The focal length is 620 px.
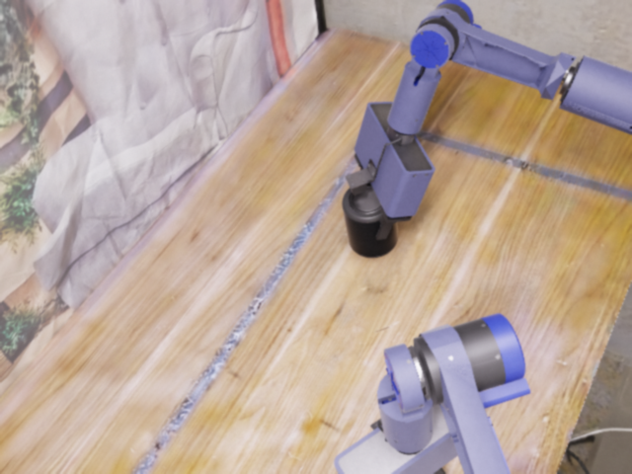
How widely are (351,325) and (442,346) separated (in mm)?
455

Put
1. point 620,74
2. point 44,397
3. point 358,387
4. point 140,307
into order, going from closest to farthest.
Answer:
point 620,74
point 358,387
point 44,397
point 140,307

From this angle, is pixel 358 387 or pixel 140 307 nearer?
pixel 358 387

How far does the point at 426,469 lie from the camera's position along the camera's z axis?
62.0 cm

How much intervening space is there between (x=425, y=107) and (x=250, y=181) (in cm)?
43.0

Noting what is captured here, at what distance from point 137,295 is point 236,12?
0.521 m

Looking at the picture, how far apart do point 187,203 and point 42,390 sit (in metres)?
0.386

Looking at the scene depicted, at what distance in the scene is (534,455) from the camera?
767 millimetres

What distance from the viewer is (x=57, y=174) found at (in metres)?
0.867

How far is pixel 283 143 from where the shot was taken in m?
1.165

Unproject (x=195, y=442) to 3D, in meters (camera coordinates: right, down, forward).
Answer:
(-0.165, 0.281, 0.846)

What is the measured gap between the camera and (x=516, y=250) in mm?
947

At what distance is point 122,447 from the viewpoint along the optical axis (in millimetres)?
858

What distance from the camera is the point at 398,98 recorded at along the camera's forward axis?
0.785 metres

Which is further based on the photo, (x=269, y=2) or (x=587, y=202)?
(x=269, y=2)

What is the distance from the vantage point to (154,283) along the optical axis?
101.7 cm

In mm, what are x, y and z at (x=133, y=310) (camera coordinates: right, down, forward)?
(-292, 118, 992)

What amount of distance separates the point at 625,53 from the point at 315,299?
67.0 centimetres

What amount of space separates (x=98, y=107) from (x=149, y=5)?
0.170 meters

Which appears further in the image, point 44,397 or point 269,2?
point 269,2

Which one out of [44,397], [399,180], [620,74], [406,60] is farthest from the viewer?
[406,60]

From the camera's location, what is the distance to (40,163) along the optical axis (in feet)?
2.702

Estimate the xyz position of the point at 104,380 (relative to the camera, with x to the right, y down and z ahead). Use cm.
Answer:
(-31.7, 21.5, 92.5)
